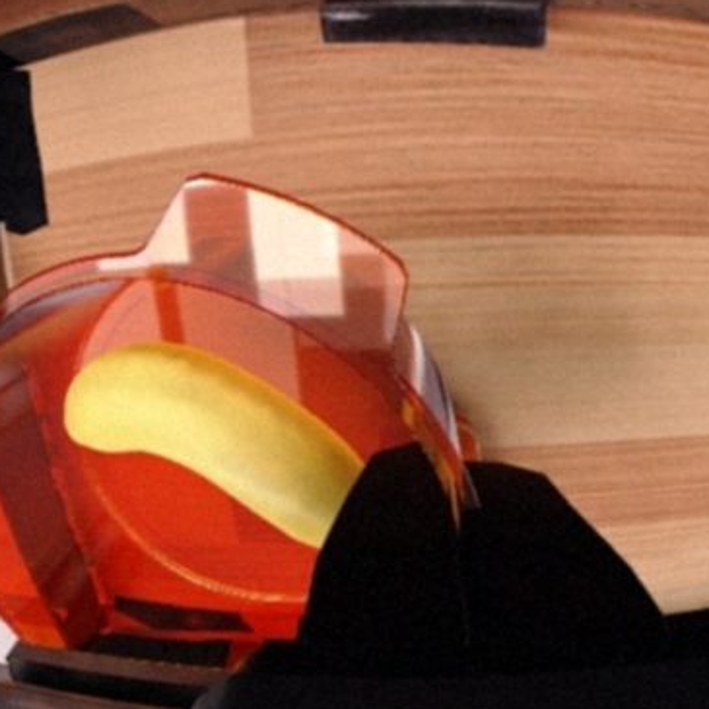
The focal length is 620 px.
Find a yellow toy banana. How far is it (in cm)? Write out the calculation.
Position in the image: (305, 457)
Endpoints: (196, 471), (242, 369)
Size in pixels = √((242 − 196)² + (471 − 369)²) = 112 px
True size ≈ 1.8 cm
Distance = focal length × true size / size in pixels = 620 × 1.8 / 112 = 10.0 cm
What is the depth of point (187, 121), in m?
0.14
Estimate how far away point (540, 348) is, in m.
0.16
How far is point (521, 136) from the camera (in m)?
0.14
